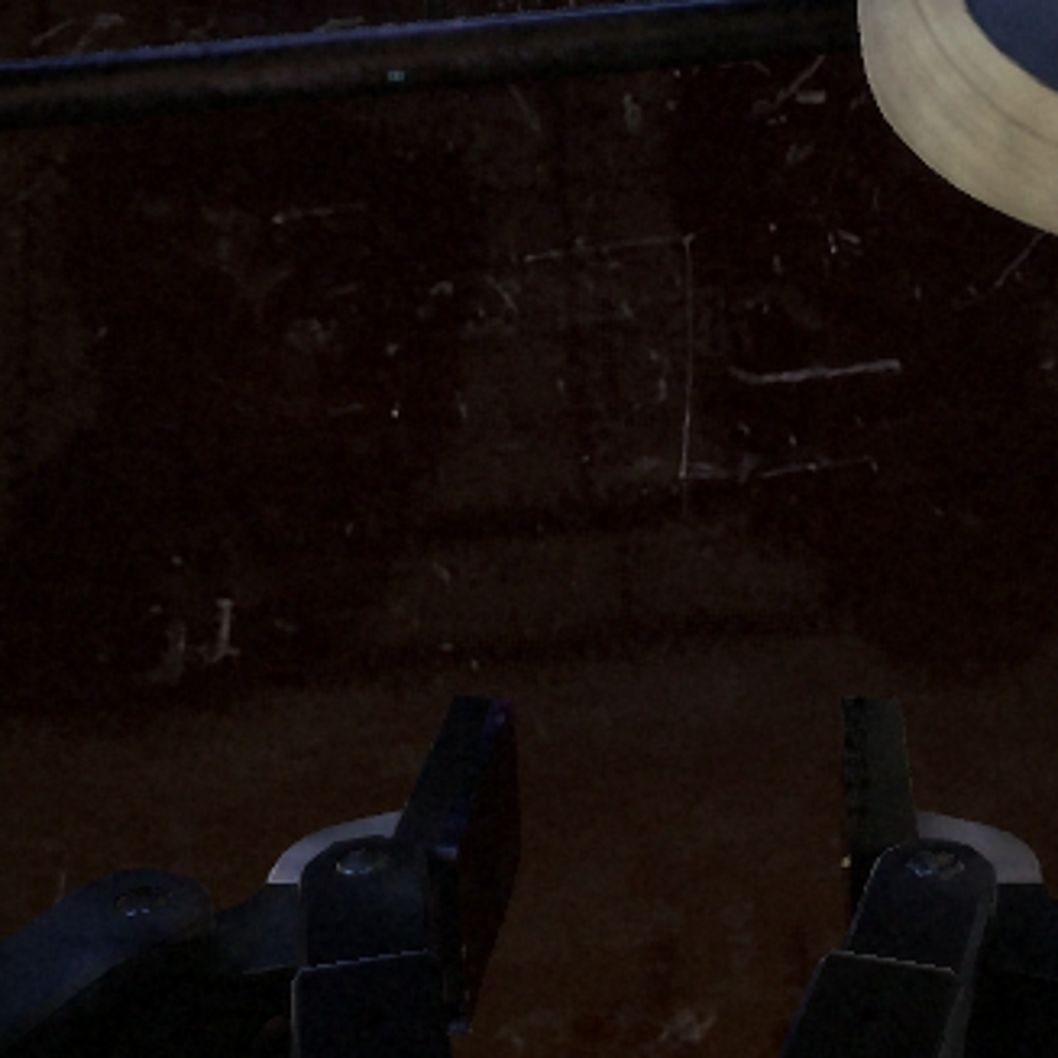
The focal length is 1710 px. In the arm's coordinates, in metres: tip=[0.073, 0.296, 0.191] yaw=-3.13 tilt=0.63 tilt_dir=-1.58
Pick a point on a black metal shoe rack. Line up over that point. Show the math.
Black metal shoe rack: at (88, 92)
Spot straight below the gripper: (719, 899)
Gap right in the image ≈ -0.108 m
Gap up in the image ≈ 0.125 m
Image right, in the arm's axes = (cos(yaw), sin(yaw)) = (cos(-3.13), sin(-3.13)) = (-1.000, -0.012)
Image up, in the arm's axes = (-sin(yaw), cos(yaw)) = (0.012, -1.000)
Move = gap right × image right + gap up × image up = -0.108 × (-1.000, -0.012) + 0.125 × (0.012, -1.000) = (0.110, -0.124) m
Goal = tip + move = (0.073, 0.296) + (0.110, -0.124) = (0.183, 0.172) m
Distance to move = √(0.110² + (-0.124)²) = 0.166 m
Lined up before the move (within 0.02 m)? 0.166 ≥ 0.02, so no
